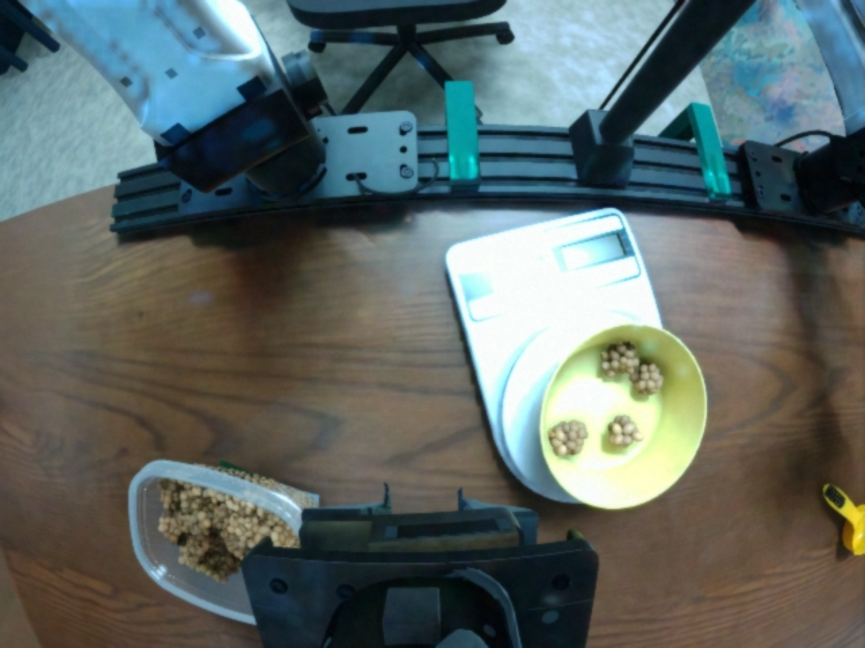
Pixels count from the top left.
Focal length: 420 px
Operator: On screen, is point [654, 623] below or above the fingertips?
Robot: Below
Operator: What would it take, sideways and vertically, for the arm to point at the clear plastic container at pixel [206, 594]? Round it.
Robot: 0.18 m left, 0.12 m down
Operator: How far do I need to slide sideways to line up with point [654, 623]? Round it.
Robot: 0.23 m right
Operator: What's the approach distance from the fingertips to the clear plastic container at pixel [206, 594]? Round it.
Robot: 0.05 m
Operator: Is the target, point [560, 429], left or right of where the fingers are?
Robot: Right
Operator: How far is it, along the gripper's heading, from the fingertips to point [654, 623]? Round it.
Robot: 0.11 m
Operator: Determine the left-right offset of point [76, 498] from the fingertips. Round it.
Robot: 0.40 m left
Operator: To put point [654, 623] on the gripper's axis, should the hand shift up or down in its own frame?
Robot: Down
